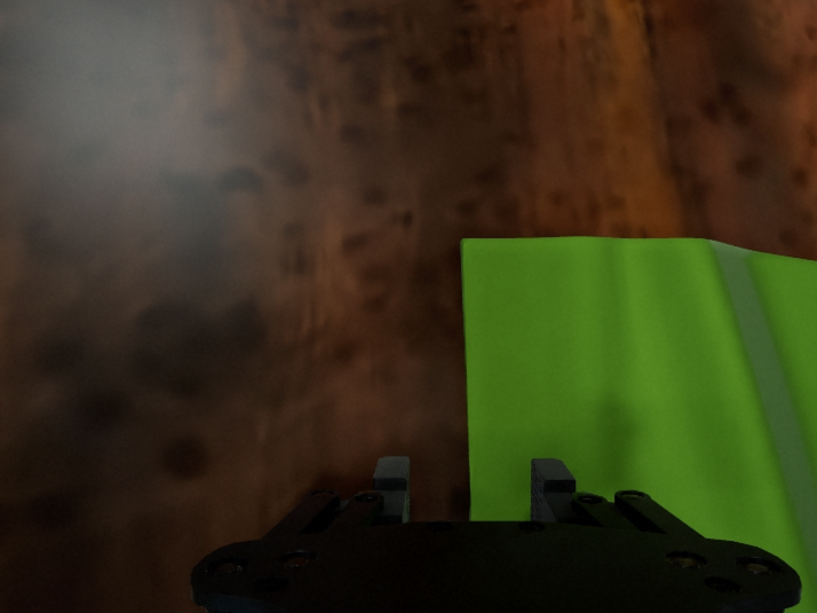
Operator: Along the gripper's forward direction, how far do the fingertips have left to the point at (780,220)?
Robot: Around 0.082 meters
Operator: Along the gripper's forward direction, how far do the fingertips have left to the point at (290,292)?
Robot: Around 0.025 meters
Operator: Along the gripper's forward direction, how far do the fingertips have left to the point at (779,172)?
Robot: Around 0.089 meters
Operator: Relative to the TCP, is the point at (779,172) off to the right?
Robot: Yep
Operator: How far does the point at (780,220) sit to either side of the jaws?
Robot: Right: 0.121 meters
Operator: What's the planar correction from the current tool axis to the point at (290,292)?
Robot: Left: 0.052 meters, then up: 0.052 meters
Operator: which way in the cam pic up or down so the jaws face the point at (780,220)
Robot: Up
